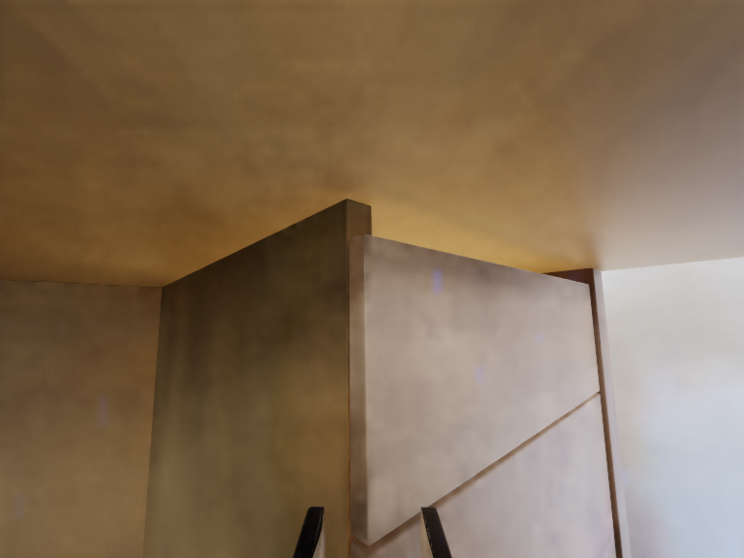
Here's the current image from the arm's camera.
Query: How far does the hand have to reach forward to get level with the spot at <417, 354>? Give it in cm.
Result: Close to 2.8 centimetres.
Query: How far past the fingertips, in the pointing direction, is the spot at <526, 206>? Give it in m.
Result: 0.033 metres.
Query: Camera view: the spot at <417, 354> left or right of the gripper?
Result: Hmm, right.
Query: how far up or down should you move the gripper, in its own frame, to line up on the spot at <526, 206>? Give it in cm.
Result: Move the gripper 15.2 centimetres up.
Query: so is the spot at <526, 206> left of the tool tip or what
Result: No.
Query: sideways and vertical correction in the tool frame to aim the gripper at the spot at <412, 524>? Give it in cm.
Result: It's 1.9 centimetres right and 1.2 centimetres down.
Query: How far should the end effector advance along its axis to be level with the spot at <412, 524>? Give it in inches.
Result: That'd be 0.8 inches.
